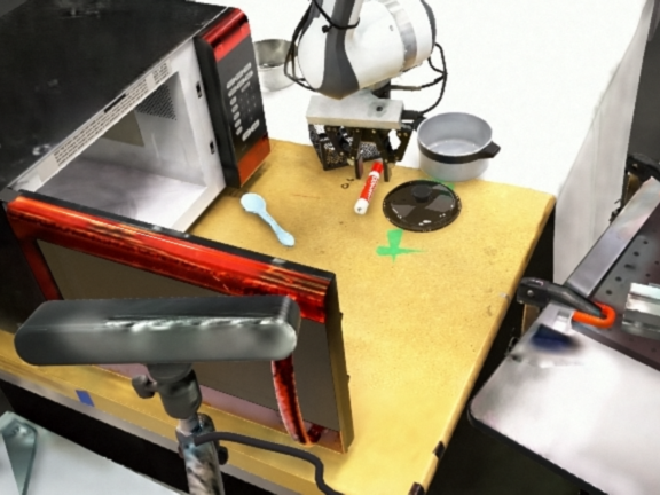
Tell me the width of the dark pot lid at pixel x=414, y=215 in the real world.
~0.4 ft
Camera-to-grey pot at pixel x=445, y=142 range?
~4.3 ft
Next, the distance between the grey pot at pixel x=445, y=142 and the dark pot lid at pixel x=414, y=215.
~0.7 ft
What depth would a depth sensor at the camera report for the dark pot lid at pixel x=414, y=215?
~3.8 ft
